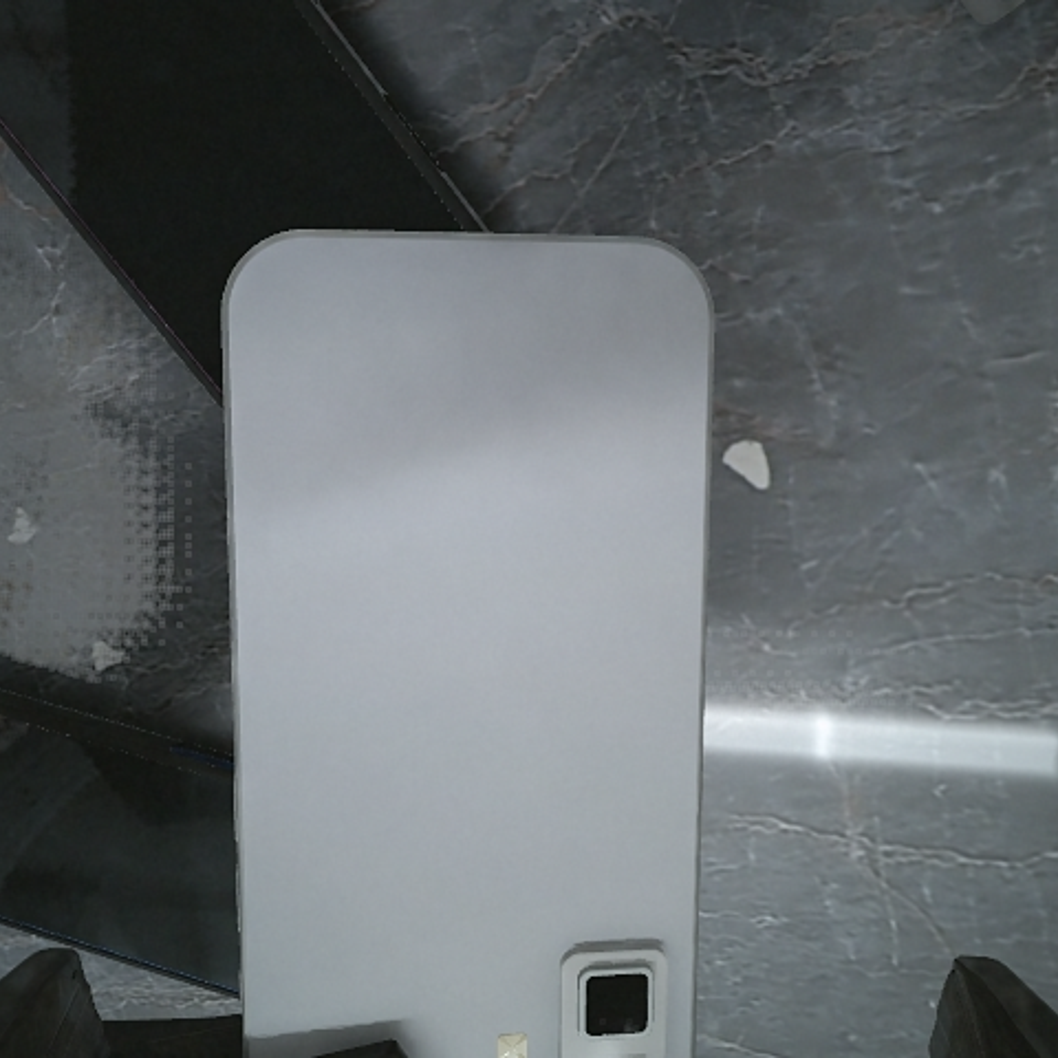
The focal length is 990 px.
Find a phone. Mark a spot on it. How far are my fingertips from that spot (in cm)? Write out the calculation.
Where the fingertips would meet: at (496, 1025), depth: about 9.5 cm
Phone: at (490, 448), depth: about 14.4 cm
Forward = object depth - fingertip depth = 14.4 - 9.5 = 4.9 cm
Right of the fingertips: about -0.1 cm
Down from the fingertips: about -6.0 cm
Total distance = sqrt(forward^2 + right^2 + down^2) = sqrt(4.9^2 + (-0.1)^2 + (-6.0)^2) = 7.7 cm
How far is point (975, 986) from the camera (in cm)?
8.4
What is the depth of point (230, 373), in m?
0.139
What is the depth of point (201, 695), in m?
0.273
